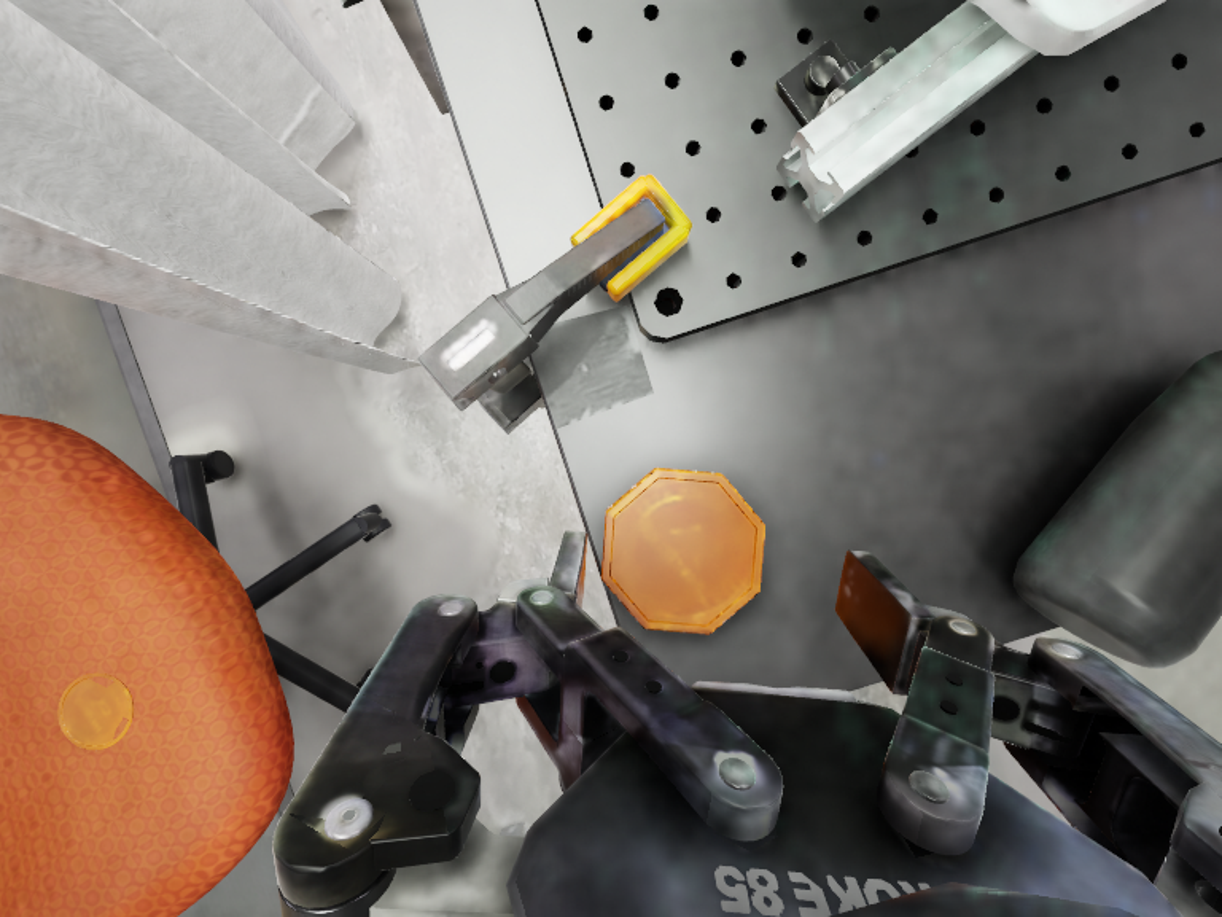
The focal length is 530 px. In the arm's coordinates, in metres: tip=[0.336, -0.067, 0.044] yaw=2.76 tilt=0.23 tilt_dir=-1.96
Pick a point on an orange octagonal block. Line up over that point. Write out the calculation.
Orange octagonal block: pixel (659, 565)
Where the gripper would land: (690, 534)
Gap right in the picture ≈ -0.011 m
Gap up in the picture ≈ -0.013 m
Picture right, in the arm's axes = (cos(yaw), sin(yaw)) = (cos(2.76), sin(2.76)) = (-0.928, 0.372)
Picture up, in the arm's axes = (-sin(yaw), cos(yaw)) = (-0.372, -0.928)
Move = gap right × picture right + gap up × picture up = -0.011 × (-0.928, 0.372) + (-0.013) × (-0.372, -0.928) = (0.015, 0.008) m
New position = tip + move = (0.336, -0.067) + (0.015, 0.008) = (0.351, -0.059) m
Distance to move = √(0.015² + 0.008²) = 0.017 m
Lined up before moving (within 0.02 m)? 0.017 < 0.02, so yes
